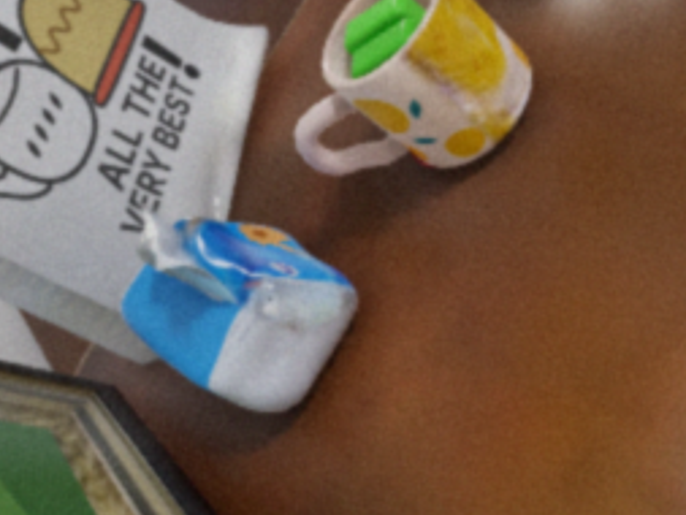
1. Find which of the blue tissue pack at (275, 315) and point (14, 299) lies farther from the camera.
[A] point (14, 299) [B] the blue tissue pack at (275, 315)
[A] point (14, 299)
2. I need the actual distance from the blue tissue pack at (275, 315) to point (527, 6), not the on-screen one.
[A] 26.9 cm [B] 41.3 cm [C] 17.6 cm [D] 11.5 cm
[A] 26.9 cm
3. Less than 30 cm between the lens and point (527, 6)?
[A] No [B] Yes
[A] No
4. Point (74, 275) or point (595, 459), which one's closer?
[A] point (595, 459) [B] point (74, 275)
[A] point (595, 459)
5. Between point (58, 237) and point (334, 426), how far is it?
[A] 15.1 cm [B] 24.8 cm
[B] 24.8 cm
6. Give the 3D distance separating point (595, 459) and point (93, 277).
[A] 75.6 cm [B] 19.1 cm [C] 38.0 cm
[C] 38.0 cm
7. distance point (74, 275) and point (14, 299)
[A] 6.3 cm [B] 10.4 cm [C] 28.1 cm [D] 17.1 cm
[A] 6.3 cm
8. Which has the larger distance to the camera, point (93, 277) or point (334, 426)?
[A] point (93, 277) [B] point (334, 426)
[A] point (93, 277)
